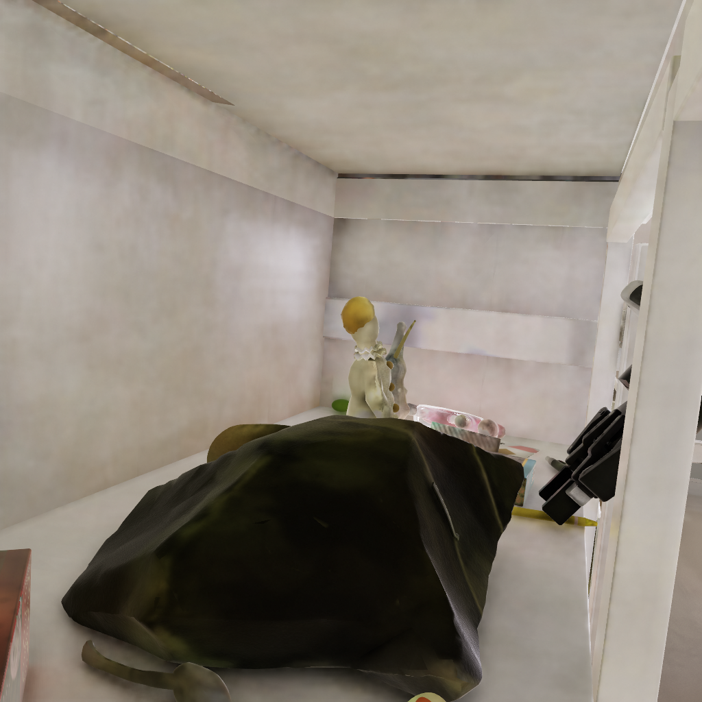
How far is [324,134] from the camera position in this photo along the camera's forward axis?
2.305 feet

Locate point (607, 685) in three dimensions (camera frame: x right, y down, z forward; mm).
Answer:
(129, 169, 299)

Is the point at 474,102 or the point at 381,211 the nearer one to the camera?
the point at 474,102

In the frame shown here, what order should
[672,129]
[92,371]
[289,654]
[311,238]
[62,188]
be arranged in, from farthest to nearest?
[311,238]
[92,371]
[62,188]
[289,654]
[672,129]

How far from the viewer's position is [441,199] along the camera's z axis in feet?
2.867

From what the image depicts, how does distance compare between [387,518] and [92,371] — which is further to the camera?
[92,371]

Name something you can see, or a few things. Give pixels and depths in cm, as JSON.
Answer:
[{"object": "figurine", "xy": [367, 360], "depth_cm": 46.9}, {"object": "black bag", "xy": [222, 551], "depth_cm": 29.1}]

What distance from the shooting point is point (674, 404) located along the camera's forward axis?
0.920 ft

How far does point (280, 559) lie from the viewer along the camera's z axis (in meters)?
0.294

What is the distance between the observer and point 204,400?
65.8 cm

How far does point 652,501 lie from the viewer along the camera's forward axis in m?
0.286

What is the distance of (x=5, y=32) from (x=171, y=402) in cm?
34.0

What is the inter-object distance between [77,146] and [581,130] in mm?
472

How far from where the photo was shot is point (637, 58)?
0.422 m

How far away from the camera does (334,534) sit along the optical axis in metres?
0.305

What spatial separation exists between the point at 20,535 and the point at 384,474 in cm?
27.7

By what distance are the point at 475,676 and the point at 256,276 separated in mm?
550

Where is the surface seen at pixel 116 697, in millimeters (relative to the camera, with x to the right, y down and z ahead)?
(-107, 158, 271)
